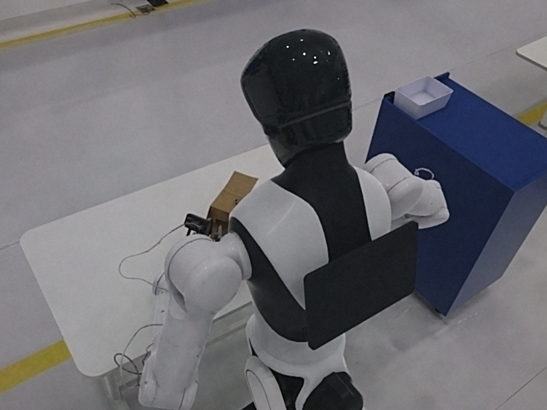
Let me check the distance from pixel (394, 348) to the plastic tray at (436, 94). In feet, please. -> 3.5
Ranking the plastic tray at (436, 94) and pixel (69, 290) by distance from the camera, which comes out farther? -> plastic tray at (436, 94)
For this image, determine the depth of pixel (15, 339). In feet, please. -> 7.4
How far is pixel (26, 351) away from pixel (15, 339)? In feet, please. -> 0.3
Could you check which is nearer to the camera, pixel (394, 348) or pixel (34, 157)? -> pixel (394, 348)
